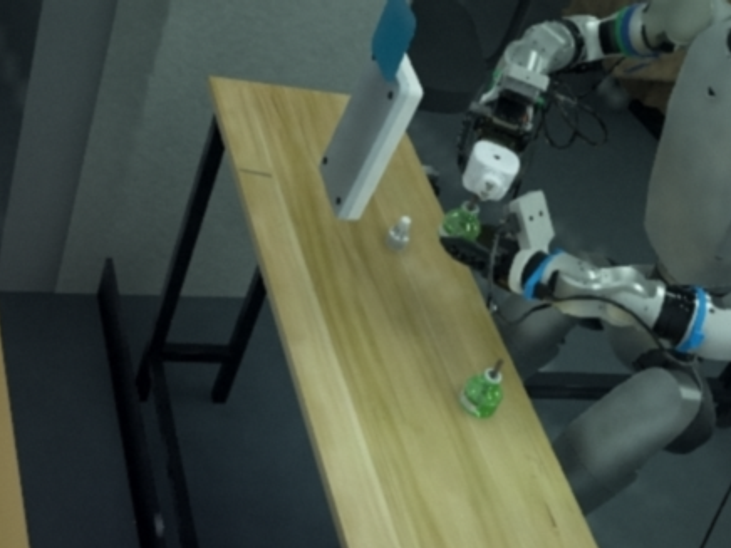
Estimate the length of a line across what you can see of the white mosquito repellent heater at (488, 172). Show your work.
Real size ~ 5.2 cm
Opposite edges: (468, 164), (511, 181)
Size in pixels = sqrt((511 - 468)**2 + (181 - 164)**2) = 46 px
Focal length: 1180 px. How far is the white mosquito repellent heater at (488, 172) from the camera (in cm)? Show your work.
Distance from the camera = focal length * real size / size in pixels = 1180 * 5.2 / 46 = 133.4 cm
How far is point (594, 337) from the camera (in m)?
2.701
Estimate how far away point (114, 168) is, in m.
2.079
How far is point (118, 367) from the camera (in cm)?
208.6
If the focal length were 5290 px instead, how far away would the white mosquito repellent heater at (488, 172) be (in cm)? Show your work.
Distance from the camera = focal length * real size / size in pixels = 5290 * 5.2 / 46 = 598.0 cm
